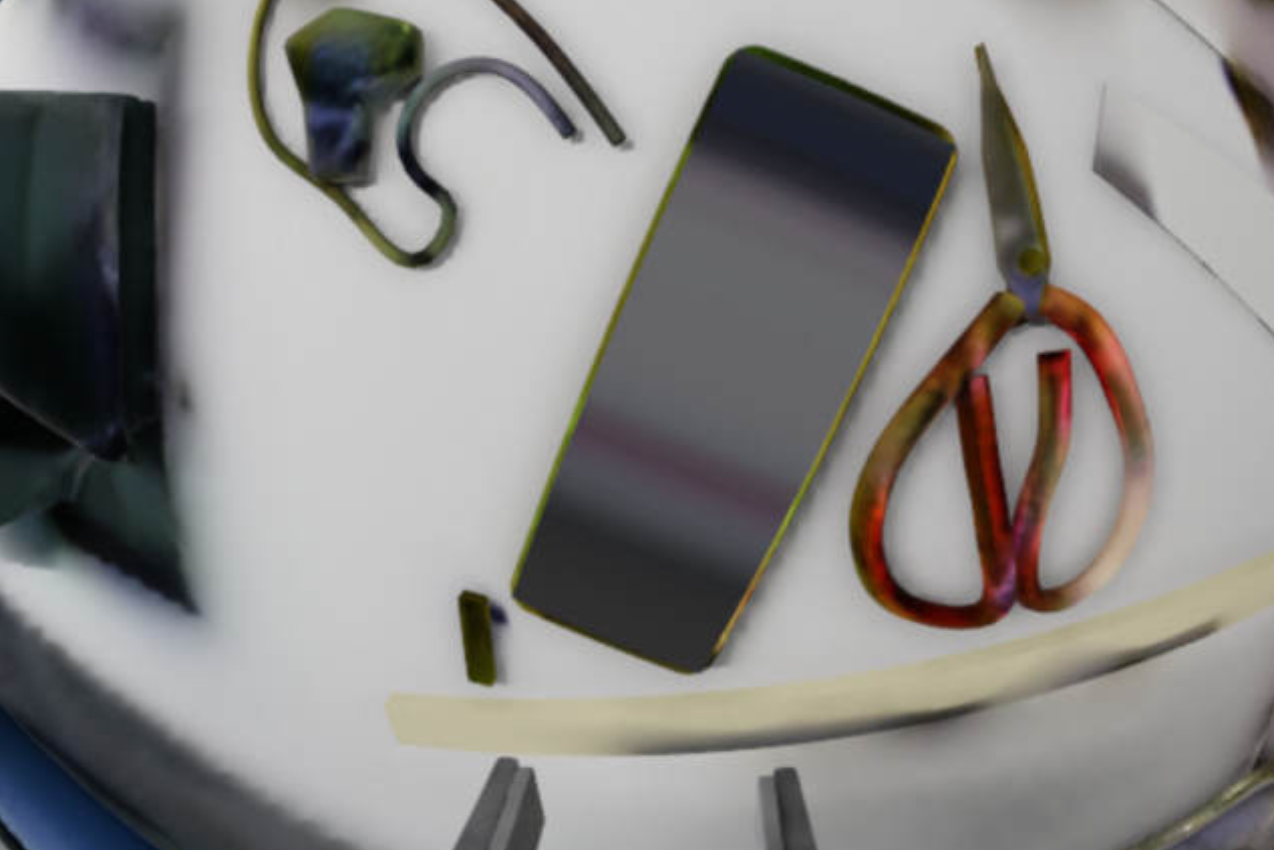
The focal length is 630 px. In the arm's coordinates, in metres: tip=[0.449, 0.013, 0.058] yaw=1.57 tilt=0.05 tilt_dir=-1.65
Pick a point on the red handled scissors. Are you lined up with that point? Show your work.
Red handled scissors: pixel (1019, 274)
Spot straight below the gripper: (678, 617)
Offset right in the image ~ 0.095 m
Offset up in the image ~ 0.102 m
Image right, in the arm's axes = (cos(yaw), sin(yaw)) = (cos(1.57), sin(1.57)) = (0.001, 1.000)
Image up, in the arm's axes = (-sin(yaw), cos(yaw)) = (-1.000, 0.001)
Move = offset right * image right + offset up * image up = 0.095 * (0.001, 1.000) + 0.102 * (-1.000, 0.001) = (-0.102, 0.095) m
Goal = tip + move = (0.449, 0.013) + (-0.102, 0.095) = (0.347, 0.108) m
Length of the move = sqrt((-0.102)**2 + 0.095**2) = 0.139 m
Lined up (within 0.02 m)? 0.139 >= 0.02, so no
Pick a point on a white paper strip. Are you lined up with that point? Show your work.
White paper strip: pixel (1240, 238)
Spot straight below the gripper: (678, 617)
Offset right in the image ~ 0.189 m
Offset up in the image ~ 0.120 m
Image right, in the arm's axes = (cos(yaw), sin(yaw)) = (cos(1.57), sin(1.57)) = (0.001, 1.000)
Image up, in the arm's axes = (-sin(yaw), cos(yaw)) = (-1.000, 0.001)
Move = offset right * image right + offset up * image up = 0.189 * (0.001, 1.000) + 0.120 * (-1.000, 0.001) = (-0.120, 0.189) m
Goal = tip + move = (0.449, 0.013) + (-0.120, 0.189) = (0.329, 0.202) m
Length of the move = sqrt((-0.120)**2 + 0.189**2) = 0.224 m
Lined up (within 0.02 m)? 0.224 >= 0.02, so no
